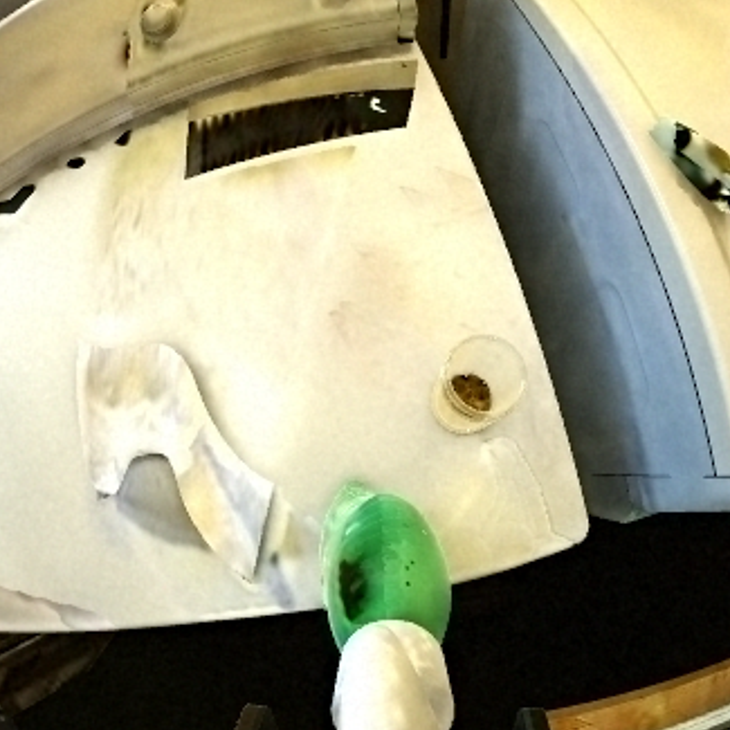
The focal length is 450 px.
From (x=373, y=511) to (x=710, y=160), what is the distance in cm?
32.9

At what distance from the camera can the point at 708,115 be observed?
0.291m

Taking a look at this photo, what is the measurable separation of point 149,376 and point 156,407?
0.032 meters

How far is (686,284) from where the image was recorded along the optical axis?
26.1cm

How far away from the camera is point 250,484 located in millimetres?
323

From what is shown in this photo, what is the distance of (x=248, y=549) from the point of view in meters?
0.308

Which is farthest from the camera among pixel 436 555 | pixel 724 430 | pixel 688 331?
pixel 688 331

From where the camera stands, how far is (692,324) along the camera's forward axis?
262 millimetres

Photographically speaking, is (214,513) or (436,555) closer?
(436,555)

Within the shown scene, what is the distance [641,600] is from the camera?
997 mm

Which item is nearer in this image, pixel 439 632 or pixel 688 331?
pixel 439 632

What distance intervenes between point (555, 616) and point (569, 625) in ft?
0.215

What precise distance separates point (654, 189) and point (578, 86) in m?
0.134

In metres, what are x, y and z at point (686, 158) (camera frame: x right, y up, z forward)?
(0.242, 0.168, 0.261)

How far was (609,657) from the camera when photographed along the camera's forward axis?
27.74 inches

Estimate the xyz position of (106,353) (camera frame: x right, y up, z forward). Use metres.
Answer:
(-0.230, 0.014, 0.357)

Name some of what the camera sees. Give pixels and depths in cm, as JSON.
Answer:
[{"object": "clear cylindrical container", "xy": [508, 385], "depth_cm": 26.7}, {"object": "green spray bottle", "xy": [412, 569], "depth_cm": 14.9}, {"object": "white cloth", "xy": [140, 418], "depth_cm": 32.4}, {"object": "scrub brush", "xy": [681, 144], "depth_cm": 25.1}, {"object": "white appliance", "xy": [679, 495], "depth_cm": 30.4}]

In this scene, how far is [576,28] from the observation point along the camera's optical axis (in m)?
0.315
